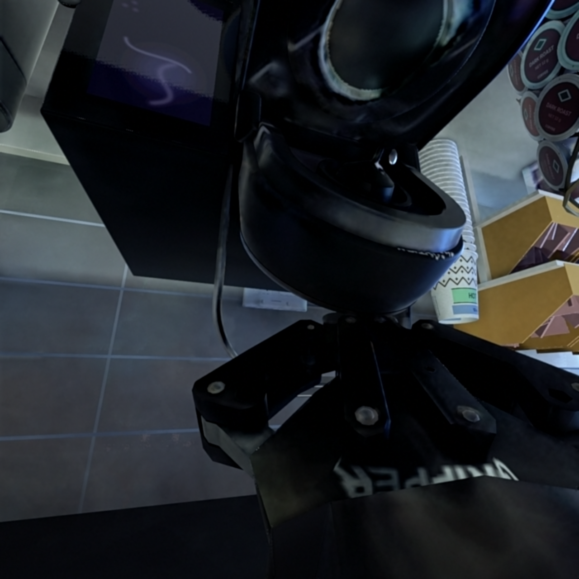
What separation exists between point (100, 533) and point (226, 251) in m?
0.348

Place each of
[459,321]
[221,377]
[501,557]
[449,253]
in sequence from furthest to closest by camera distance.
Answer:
[459,321] → [449,253] → [221,377] → [501,557]

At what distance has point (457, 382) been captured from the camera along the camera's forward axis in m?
0.081

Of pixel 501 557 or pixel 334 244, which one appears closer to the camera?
pixel 501 557

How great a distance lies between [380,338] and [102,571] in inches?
13.48

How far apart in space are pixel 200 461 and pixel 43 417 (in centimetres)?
21.6

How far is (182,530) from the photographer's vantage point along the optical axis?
0.321 m

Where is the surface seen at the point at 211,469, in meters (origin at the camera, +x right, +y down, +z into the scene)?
(-0.115, 0.264, 0.412)

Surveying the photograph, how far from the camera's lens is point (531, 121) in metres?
0.291

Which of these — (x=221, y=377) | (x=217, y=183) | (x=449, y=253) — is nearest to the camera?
(x=221, y=377)

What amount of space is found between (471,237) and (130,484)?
0.644 metres

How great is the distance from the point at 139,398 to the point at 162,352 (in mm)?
70

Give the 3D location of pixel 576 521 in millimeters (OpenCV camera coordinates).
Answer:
(36, 29, 36)

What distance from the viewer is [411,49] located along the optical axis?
0.425 feet

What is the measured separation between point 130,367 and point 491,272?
619 mm

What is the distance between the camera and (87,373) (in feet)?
1.308

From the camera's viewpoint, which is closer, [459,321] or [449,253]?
[449,253]

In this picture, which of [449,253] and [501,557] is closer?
[501,557]

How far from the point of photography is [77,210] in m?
0.454

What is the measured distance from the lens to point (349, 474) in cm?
6.3

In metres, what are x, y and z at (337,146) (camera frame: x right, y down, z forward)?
(0.029, -0.085, 0.167)

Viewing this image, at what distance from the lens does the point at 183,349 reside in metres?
0.445

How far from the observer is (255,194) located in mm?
114
